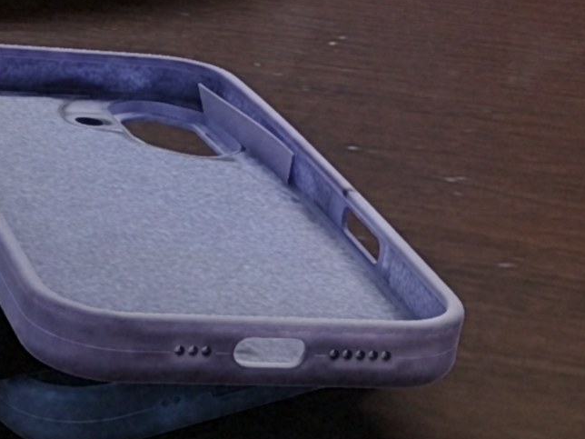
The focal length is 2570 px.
depth at the lavender phone case near (69, 187) (cm)	47.8
point (16, 375) depth (from camera) (cm)	43.0
point (358, 29) depth estimate (cm)	66.6
